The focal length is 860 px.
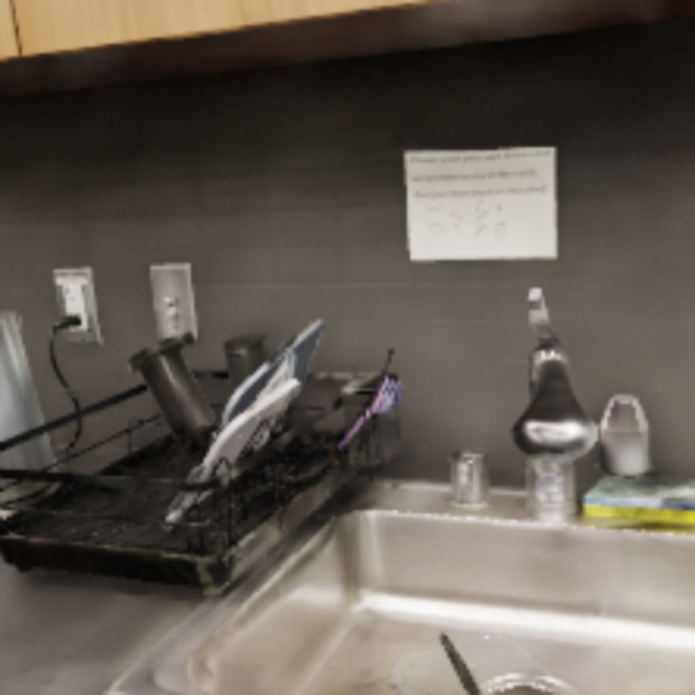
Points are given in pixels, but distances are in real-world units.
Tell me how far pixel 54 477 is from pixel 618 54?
0.719 meters

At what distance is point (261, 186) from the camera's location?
1.120 meters

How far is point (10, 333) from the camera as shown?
3.454ft

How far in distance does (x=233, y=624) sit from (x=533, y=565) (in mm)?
340

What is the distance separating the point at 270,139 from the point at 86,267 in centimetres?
34.8

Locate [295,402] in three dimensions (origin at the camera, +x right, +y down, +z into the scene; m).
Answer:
(-0.068, 0.076, 1.169)

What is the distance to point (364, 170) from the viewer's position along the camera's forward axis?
3.485 ft

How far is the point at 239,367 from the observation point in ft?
3.603

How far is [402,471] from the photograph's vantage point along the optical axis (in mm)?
1098

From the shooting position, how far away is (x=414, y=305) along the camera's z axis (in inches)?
42.29

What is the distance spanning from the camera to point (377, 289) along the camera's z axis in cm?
108.9

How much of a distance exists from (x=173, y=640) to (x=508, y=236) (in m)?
0.580

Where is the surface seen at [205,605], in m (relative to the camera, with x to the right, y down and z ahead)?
(-0.128, 0.235, 0.780)

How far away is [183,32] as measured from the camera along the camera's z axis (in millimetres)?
790

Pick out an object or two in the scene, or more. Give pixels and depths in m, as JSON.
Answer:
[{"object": "black dish rack", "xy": [214, 555], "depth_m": 0.769}, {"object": "tilted black cup", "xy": [183, 399], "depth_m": 1.071}]
